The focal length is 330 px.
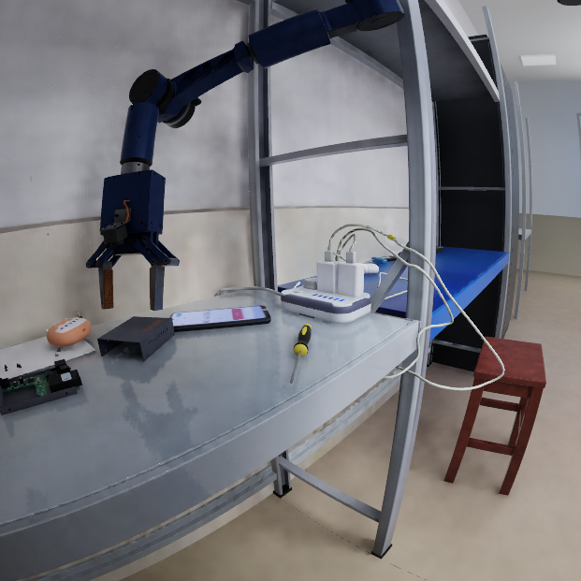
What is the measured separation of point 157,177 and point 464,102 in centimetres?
162.8

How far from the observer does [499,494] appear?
77.4cm

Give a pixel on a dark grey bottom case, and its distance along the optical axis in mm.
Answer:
(31, 397), 265 mm

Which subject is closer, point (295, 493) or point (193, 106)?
point (193, 106)

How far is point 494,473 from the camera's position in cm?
86.9

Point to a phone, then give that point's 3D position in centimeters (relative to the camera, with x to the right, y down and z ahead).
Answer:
(252,312), at (-6.2, 3.7, 52.6)

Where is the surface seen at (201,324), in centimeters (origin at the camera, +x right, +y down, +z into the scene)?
(-13.4, 5.1, 47.8)

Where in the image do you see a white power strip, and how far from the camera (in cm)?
(313, 302), 51.2 cm

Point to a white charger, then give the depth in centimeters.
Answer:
[326, 283], 55.0 centimeters

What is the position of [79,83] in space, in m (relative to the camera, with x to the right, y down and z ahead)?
(-0.387, -0.362, 0.415)

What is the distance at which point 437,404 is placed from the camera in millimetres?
1357

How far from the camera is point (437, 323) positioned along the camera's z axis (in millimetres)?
566

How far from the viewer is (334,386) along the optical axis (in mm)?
333

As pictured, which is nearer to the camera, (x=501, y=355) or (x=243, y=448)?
(x=243, y=448)

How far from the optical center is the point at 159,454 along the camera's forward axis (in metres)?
0.22

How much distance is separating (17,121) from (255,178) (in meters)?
0.51

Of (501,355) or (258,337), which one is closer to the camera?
(258,337)

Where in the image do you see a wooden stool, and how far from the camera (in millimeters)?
[520,360], 801 millimeters

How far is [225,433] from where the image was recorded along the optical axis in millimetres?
248

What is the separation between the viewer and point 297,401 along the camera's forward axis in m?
0.29

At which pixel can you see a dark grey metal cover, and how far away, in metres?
[129, 334], 0.391 metres

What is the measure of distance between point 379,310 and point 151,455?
490 mm

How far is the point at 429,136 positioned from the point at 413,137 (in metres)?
0.03
